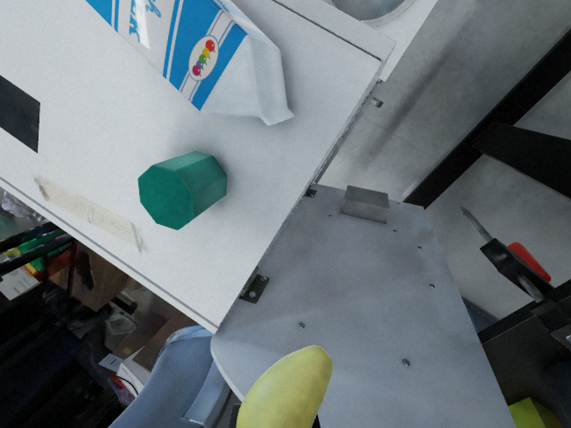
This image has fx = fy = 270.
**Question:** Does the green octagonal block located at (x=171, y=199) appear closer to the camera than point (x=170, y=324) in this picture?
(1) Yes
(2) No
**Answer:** (1)

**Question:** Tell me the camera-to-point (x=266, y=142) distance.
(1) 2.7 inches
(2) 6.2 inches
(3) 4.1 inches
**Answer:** (2)

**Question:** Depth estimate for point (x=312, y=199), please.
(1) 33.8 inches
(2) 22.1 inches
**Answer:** (2)

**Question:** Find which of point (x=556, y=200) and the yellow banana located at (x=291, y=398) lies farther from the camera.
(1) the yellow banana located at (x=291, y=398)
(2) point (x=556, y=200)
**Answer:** (2)

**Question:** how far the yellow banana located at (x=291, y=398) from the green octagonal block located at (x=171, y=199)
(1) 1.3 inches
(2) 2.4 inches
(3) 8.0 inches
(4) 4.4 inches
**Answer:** (4)

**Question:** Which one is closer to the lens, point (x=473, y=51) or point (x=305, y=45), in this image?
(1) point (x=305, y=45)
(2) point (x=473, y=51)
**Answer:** (1)

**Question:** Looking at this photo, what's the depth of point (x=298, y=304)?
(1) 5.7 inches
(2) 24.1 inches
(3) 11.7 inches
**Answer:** (3)

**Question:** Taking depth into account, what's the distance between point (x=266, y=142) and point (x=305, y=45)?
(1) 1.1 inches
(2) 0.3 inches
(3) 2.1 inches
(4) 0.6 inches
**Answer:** (3)

